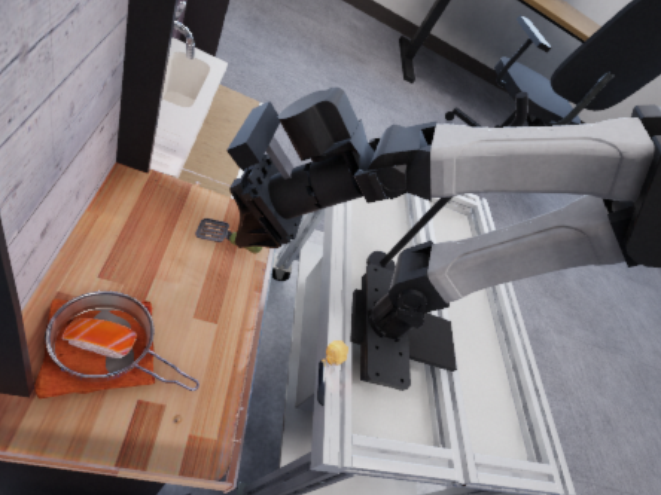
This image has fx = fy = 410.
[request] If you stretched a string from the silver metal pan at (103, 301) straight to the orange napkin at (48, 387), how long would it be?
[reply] 9.9 cm
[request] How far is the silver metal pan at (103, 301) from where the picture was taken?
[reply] 46.5 cm
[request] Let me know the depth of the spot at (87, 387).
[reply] 42.2 cm
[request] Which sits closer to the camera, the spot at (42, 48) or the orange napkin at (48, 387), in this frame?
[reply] the spot at (42, 48)
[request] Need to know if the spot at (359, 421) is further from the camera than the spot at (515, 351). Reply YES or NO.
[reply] NO
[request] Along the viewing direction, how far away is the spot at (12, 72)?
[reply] 27.7 cm
